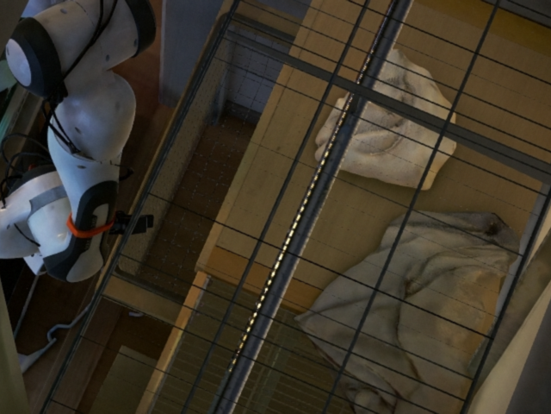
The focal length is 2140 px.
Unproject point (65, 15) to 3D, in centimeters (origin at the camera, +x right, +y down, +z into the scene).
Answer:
(-28.5, -26.0, 290.4)

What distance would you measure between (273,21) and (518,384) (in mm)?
1478

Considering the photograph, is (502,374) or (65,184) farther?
(65,184)

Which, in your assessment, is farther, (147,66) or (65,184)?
(147,66)

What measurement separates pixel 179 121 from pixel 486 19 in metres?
1.213

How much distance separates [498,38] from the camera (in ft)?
11.295

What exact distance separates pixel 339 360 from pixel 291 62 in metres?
0.926

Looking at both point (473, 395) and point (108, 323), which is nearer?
point (473, 395)

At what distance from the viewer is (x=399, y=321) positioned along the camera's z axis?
3173 millimetres

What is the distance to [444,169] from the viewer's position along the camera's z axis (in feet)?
11.045

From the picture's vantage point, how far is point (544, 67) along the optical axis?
343.4cm

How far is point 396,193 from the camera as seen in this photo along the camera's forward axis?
10.983ft

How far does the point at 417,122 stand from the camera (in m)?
2.401

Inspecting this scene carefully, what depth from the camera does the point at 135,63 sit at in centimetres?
449.2

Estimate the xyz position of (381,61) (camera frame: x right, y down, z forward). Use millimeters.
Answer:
(123, -168, 2471)

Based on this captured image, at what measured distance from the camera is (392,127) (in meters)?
3.324

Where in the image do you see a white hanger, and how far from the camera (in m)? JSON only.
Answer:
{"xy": [32, 358], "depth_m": 4.270}

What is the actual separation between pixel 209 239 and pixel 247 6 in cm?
65.2
